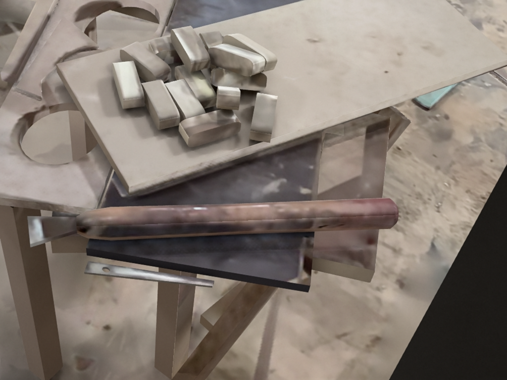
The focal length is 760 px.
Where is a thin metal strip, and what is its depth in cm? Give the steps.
Position in the image: (170, 278)
Edges: (85, 267), (214, 281)
Apparent size = sqrt((214 - 85)^2 + (281 - 267)^2) = 130 px
Real size ≈ 12.3 cm
Depth = focal length * real size / apparent size = 760 * 12.3 / 130 = 71.9 cm
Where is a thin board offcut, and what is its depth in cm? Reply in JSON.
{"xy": [71, 37], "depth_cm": 93.5}
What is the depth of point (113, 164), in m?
0.788
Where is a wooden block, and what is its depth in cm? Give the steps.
Position in the image: (225, 102)
Edges: (216, 97), (240, 99)
Apparent size = sqrt((240 - 216)^2 + (99 - 97)^2) = 24 px
Real size ≈ 2.4 cm
Depth = focal length * real size / apparent size = 760 * 2.4 / 24 = 76.0 cm
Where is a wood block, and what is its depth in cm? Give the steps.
Position in the image: (235, 54)
Edges: (207, 50), (264, 69)
Apparent size = sqrt((264 - 207)^2 + (69 - 50)^2) = 60 px
Real size ≈ 6.7 cm
Depth = focal length * real size / apparent size = 760 * 6.7 / 60 = 84.9 cm
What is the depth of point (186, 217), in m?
0.726
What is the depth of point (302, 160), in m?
0.834
